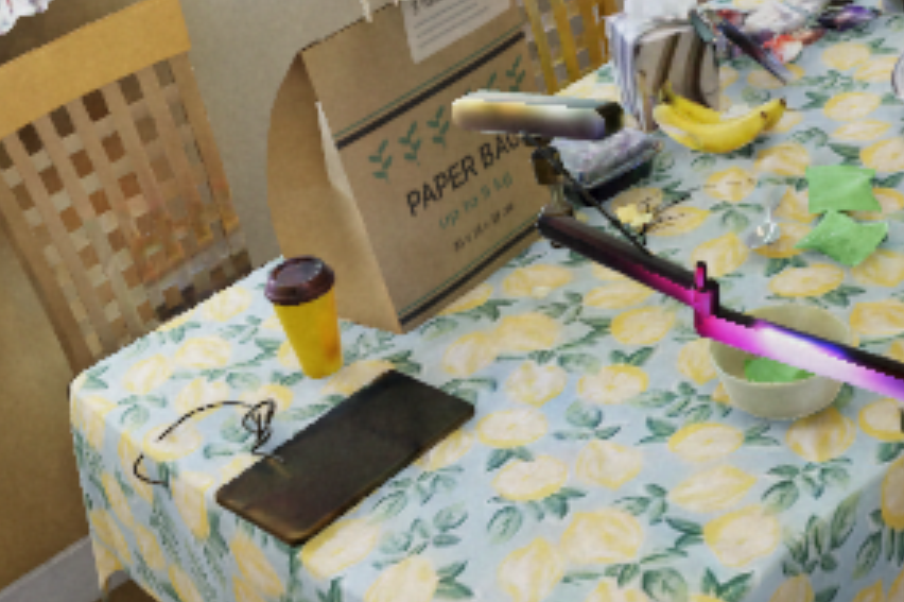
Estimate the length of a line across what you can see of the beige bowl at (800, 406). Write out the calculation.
Actual size ≈ 11.3 cm
Edges: (716, 372), (824, 406)
Size in pixels = √((824 − 716)² + (406 − 372)²) = 113 px
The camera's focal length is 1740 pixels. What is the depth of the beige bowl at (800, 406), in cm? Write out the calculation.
Distance from the camera = focal length × actual size / size in pixels = 1740 × 11.3 / 113 = 174.0 cm
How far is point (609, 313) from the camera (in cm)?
200.6
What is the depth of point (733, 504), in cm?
167.7
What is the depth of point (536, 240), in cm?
217.8
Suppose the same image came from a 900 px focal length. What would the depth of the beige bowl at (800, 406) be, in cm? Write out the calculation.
Distance from the camera = focal length × actual size / size in pixels = 900 × 11.3 / 113 = 90.0 cm
